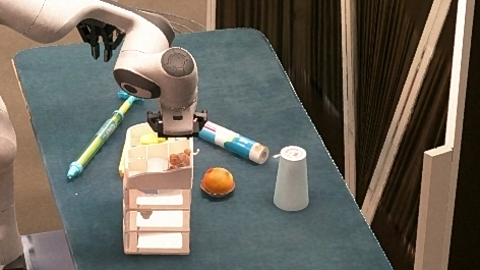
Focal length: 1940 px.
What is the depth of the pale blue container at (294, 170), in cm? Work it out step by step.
Actual span: about 15.2 cm
Edges: (291, 146), (291, 210)
Apparent span = 210 - 146 = 64 px
Depth = focal length * actual span / apparent span = 1940 * 15.2 / 64 = 460.8 cm
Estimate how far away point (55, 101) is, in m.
5.054
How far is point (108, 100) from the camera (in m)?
5.056
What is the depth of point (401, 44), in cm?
508.1
